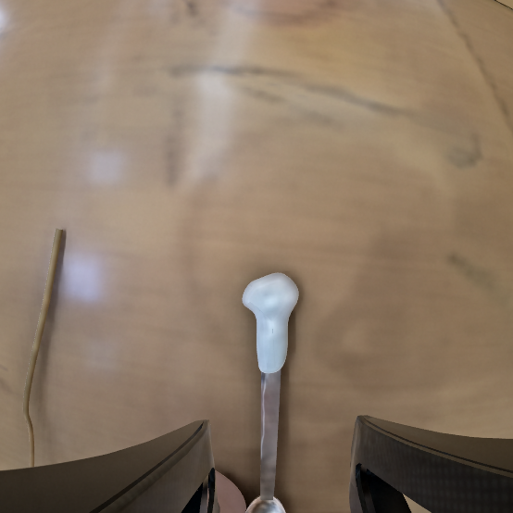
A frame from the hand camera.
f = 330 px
my fingertips and the silver spoon, less than 11cm apart?
Options: No | Yes
Yes
What advance is still needed to bring the fingertips level with pixel (253, 508)?
Options: 6.1cm | 13.0cm
6.1cm
Side offset from my fingertips to pixel (218, 481)?
Options: 2.2cm to the right | 2.2cm to the left
2.2cm to the left
Distance, please: fingertips to pixel (281, 323).
Options: 22.8cm | 5.5cm | 11.2cm | 46.3cm
5.5cm
Find the gripper displacement, left-right and up-down in the camera view, that aligns it with pixel (253, 508).
Options: 0.7cm to the left; 8.6cm down | 0.7cm to the left; 8.6cm up
0.7cm to the left; 8.6cm down
How far is pixel (218, 481) from the tool's pointing line, up or down, in the wrist camera image?
Options: 6.1cm up | 6.1cm down
6.1cm down
